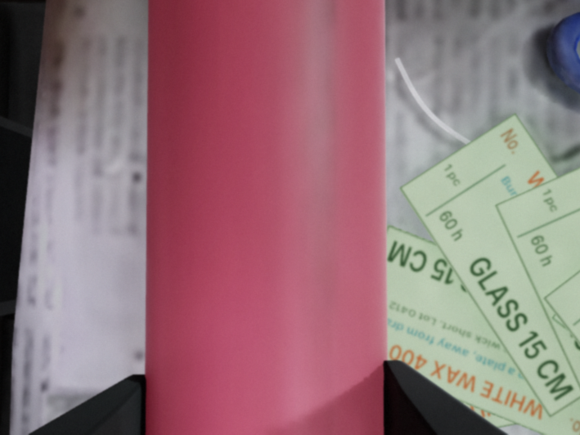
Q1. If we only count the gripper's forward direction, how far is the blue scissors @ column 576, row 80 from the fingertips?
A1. 3.9 inches

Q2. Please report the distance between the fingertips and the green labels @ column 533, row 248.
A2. 4.2 inches

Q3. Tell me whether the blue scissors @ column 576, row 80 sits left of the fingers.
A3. nope

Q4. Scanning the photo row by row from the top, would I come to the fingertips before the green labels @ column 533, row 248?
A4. nope

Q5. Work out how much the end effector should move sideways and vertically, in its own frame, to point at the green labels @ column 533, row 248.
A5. right by 2.6 inches, down by 0.5 inches

